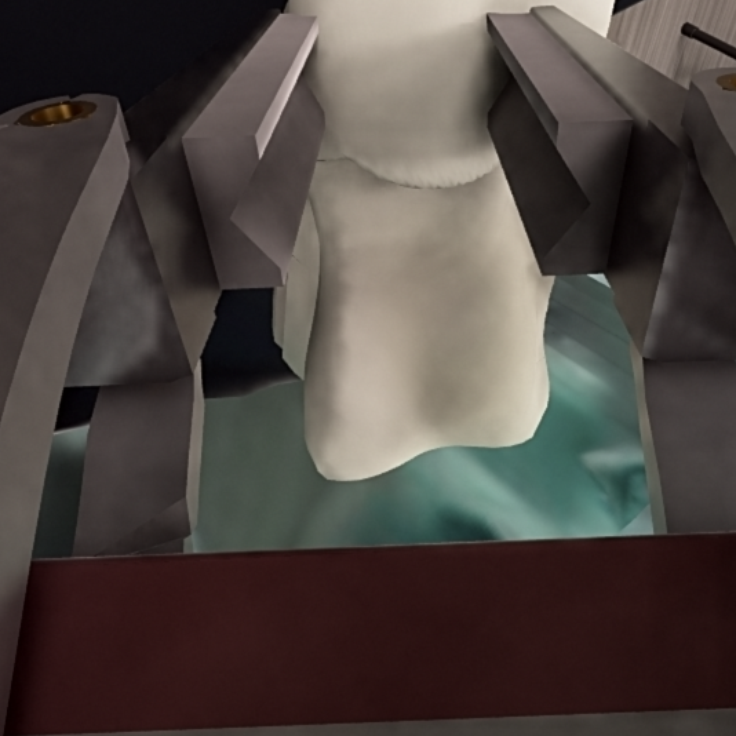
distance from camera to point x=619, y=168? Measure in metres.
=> 0.056 m
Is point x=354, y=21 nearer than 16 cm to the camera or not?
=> yes
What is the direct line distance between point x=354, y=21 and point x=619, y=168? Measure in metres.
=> 0.064 m
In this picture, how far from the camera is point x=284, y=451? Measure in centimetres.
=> 50.9 cm
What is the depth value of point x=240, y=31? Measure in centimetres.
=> 8.6 cm
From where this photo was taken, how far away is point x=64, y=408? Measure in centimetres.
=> 27.1 cm
